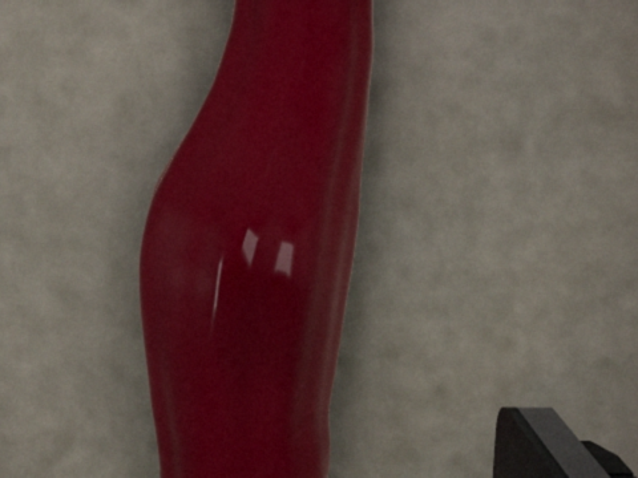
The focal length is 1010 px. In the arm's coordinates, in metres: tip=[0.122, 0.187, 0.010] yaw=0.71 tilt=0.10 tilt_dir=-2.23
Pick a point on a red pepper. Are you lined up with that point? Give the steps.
Red pepper: pixel (235, 276)
Spot straight below the gripper: (255, 360)
Offset right in the image ≈ -0.003 m
Offset up in the image ≈ 0.017 m
Image right, in the arm's axes = (cos(yaw), sin(yaw)) = (cos(0.71), sin(0.71)) = (0.758, 0.652)
Image up, in the arm's axes = (-sin(yaw), cos(yaw)) = (-0.652, 0.758)
Move = offset right × image right + offset up × image up = -0.003 × (0.758, 0.652) + 0.017 × (-0.652, 0.758) = (-0.013, 0.011) m
Target = tip + move = (0.122, 0.187) + (-0.013, 0.011) = (0.109, 0.198) m
Length of the move = √((-0.013)² + 0.011²) = 0.017 m
Lined up (within 0.02 m)? 0.017 < 0.02, so yes
